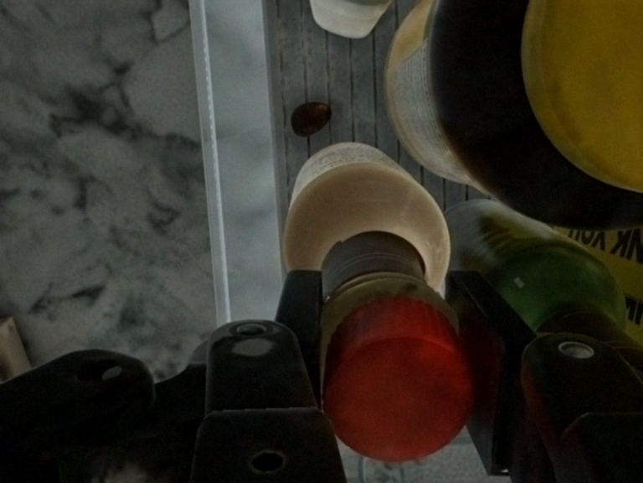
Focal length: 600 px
> Up or down from the gripper's aim in the wrist cam: how far to the almond in mm?
up by 36
> What's the depth to the almond in mm? Number only.
253
> What's the lateral misalignment of the almond relative to the jaws in mm?
left by 14
